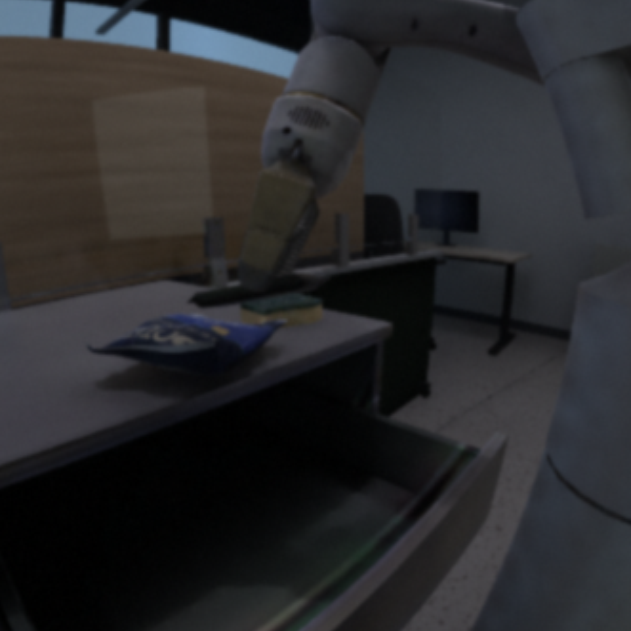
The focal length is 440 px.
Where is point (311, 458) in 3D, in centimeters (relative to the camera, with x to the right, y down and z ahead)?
(-0.4, 23.7, 70.7)

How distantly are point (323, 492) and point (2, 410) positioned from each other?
0.451 meters

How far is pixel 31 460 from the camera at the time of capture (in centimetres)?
26.7

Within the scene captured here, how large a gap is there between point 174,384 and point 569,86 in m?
0.401

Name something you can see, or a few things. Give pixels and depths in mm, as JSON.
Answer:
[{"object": "chip bag", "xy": [199, 346], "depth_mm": 364}, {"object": "drawer", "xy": [138, 582], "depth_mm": 415}]

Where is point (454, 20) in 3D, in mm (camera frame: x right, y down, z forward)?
(128, -261, 319)

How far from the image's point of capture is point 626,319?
17.8cm

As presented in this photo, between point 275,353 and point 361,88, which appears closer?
point 361,88

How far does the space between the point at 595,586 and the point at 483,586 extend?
3.797ft

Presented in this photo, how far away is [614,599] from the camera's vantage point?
17.4cm

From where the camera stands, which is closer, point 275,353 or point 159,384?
point 159,384

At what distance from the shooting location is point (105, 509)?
0.537m

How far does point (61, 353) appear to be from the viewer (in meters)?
0.492

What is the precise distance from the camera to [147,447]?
718mm

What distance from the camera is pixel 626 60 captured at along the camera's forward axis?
18.2 cm

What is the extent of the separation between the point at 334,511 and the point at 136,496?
0.293 metres

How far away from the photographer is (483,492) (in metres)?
0.509

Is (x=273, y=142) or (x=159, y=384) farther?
(x=159, y=384)
